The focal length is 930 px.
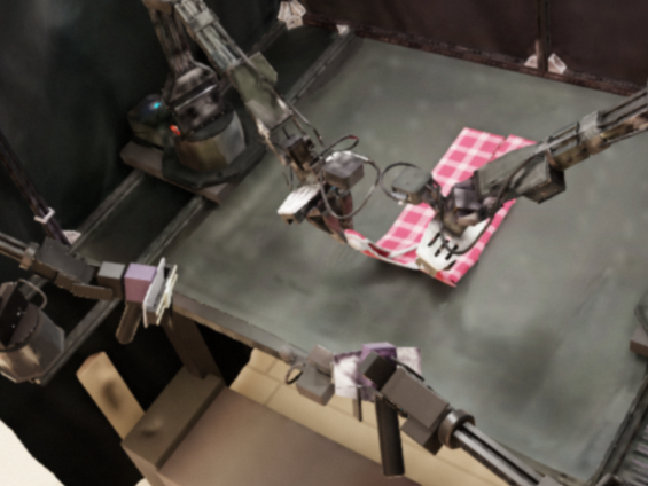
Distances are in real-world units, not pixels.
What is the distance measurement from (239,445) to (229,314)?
57.4cm

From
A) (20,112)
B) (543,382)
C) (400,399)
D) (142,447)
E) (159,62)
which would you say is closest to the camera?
(400,399)

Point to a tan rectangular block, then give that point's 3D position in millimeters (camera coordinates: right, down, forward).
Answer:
(100, 381), at (-480, 297, 1980)

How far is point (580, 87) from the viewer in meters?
1.746

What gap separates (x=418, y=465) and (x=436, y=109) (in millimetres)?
844

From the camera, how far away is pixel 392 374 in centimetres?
101.4

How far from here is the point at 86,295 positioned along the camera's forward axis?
4.424 feet

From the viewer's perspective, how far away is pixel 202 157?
67.58 inches

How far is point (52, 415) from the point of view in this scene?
1.942 m

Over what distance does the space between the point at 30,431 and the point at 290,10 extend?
105.9 cm

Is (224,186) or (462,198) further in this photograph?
(224,186)

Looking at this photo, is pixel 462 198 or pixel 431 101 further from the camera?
pixel 431 101

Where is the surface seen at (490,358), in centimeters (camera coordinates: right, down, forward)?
(24.7, 17.2, 139.8)

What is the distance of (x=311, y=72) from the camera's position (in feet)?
6.308

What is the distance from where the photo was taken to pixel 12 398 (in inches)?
72.19

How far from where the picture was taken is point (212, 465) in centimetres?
200.7

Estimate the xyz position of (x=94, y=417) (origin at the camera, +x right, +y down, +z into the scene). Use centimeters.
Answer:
(-50.3, 38.4, 202.2)

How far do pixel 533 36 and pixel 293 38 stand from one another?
0.539 meters
